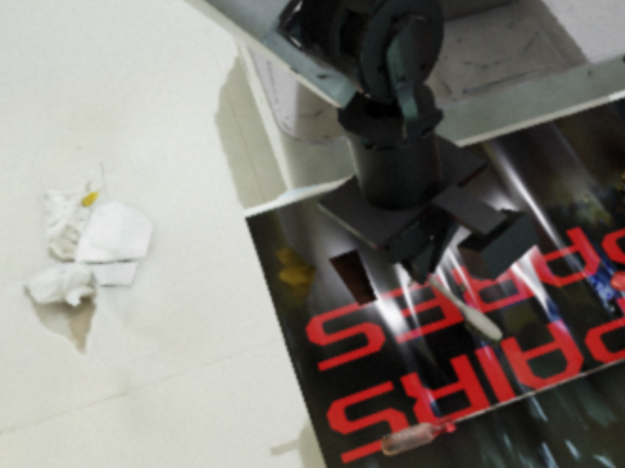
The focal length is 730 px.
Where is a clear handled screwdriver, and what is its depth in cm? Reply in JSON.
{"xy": [429, 431], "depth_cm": 55.3}
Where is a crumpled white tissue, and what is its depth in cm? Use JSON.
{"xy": [63, 285], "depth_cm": 91.5}
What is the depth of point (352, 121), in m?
0.455
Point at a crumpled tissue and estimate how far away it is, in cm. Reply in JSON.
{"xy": [68, 233], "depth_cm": 98.0}
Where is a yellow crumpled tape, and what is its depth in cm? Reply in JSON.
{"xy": [287, 257], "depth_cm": 66.1}
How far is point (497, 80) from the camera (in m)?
0.766
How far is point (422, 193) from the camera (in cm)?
48.1
